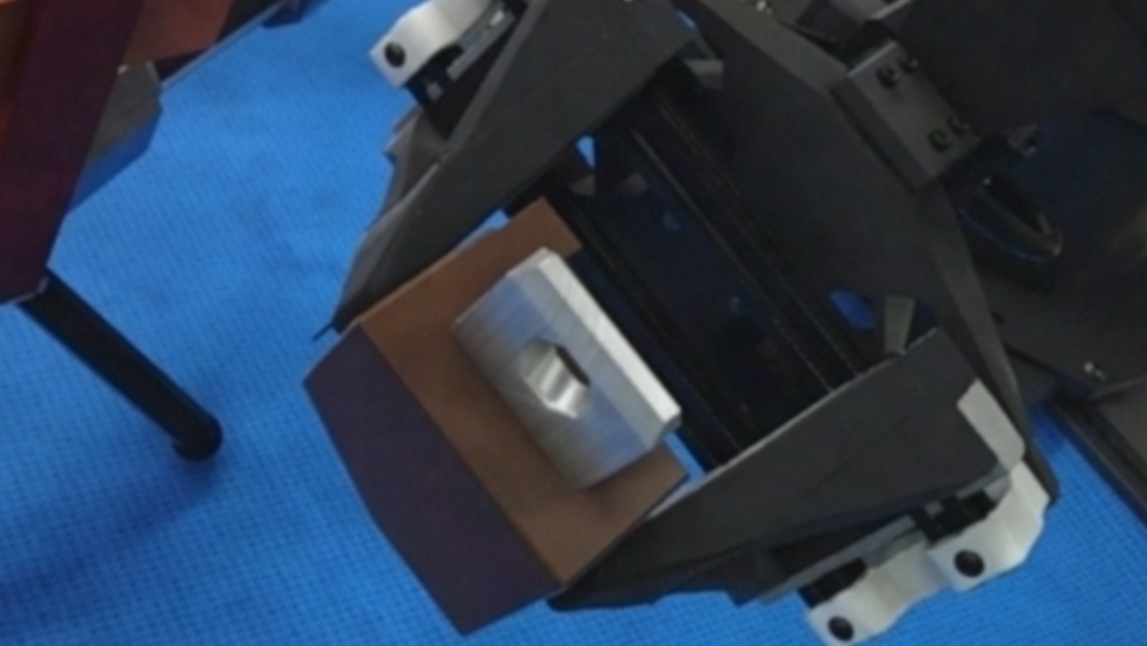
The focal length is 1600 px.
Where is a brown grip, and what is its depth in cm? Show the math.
Location: (573, 429)
Edge pixels: (407, 282), (598, 558)
Span in pixels = √((598 − 407)² + (558 − 282)²) = 336 px
Physical span ≈ 4.8 cm
Distance = focal length × physical span ÷ span in pixels = 1600 × 4.8 ÷ 336 = 22.9 cm
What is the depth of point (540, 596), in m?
0.227
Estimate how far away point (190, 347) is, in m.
0.445
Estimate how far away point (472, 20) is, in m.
0.313
